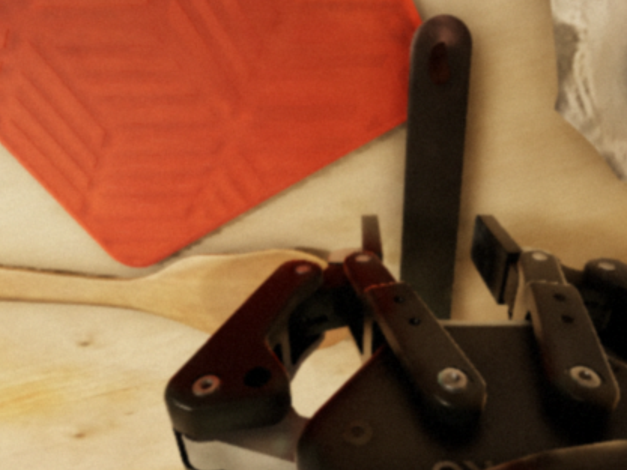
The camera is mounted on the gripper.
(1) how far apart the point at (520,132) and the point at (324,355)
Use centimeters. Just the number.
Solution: 16.4
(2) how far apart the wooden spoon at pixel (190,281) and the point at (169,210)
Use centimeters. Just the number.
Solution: 3.8
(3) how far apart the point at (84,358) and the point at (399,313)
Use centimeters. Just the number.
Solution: 23.6
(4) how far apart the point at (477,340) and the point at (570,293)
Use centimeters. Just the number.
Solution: 2.8
